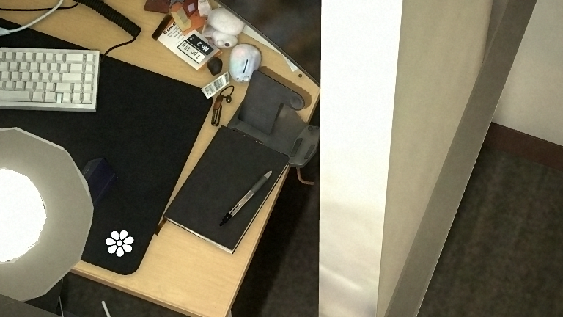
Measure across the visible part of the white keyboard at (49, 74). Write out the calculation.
Real size ≈ 11.9 cm
Endpoints: (48, 110), (50, 49)
Size in pixels = √((50 - 48)² + (110 - 49)²) = 61 px
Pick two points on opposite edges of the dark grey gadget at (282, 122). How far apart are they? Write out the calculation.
Real size ≈ 16.2 cm
Endpoints: (244, 98), (318, 144)
Size in pixels = √((318 - 244)² + (144 - 98)²) = 87 px
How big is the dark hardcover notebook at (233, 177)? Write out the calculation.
Real size ≈ 21.8 cm
Endpoints: (197, 236), (256, 141)
Size in pixels = √((256 - 197)² + (236 - 141)²) = 112 px
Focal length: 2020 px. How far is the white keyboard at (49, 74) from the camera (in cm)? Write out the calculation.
Distance = focal length · real size / size in pixels = 2020 · 11.9 / 61 = 394.1 cm
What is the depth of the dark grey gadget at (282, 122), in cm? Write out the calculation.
Distance = focal length · real size / size in pixels = 2020 · 16.2 / 87 = 376.1 cm
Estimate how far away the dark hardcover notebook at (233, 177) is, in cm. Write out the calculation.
Distance = focal length · real size / size in pixels = 2020 · 21.8 / 112 = 393.2 cm
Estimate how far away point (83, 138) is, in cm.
378.3
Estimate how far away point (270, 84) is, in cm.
370.4
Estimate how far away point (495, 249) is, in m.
4.49
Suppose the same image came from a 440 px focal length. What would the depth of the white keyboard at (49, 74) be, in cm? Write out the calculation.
Distance = focal length · real size / size in pixels = 440 · 11.9 / 61 = 85.8 cm
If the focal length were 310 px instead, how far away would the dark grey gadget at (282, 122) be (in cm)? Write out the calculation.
Distance = focal length · real size / size in pixels = 310 · 16.2 / 87 = 57.7 cm
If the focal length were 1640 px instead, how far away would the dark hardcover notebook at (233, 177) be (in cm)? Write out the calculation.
Distance = focal length · real size / size in pixels = 1640 · 21.8 / 112 = 319.2 cm
